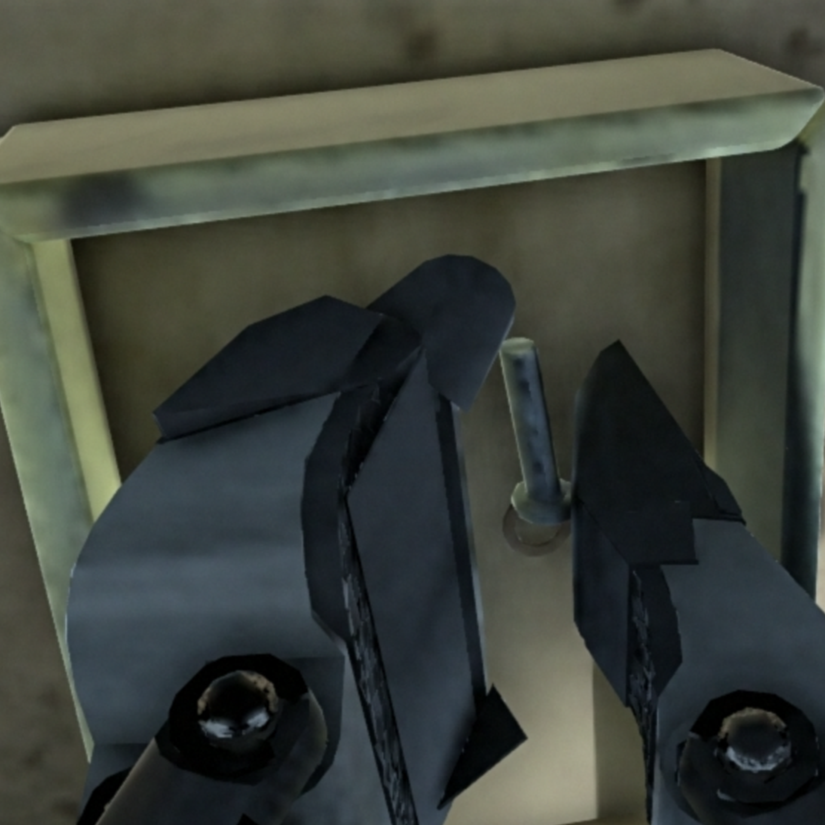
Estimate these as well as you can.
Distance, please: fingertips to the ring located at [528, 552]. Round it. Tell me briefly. 3 centimeters, roughly.
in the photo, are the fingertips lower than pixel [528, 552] No.
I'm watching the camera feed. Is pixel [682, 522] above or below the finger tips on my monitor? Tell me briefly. In the picture, pixel [682, 522] is below the finger tips.
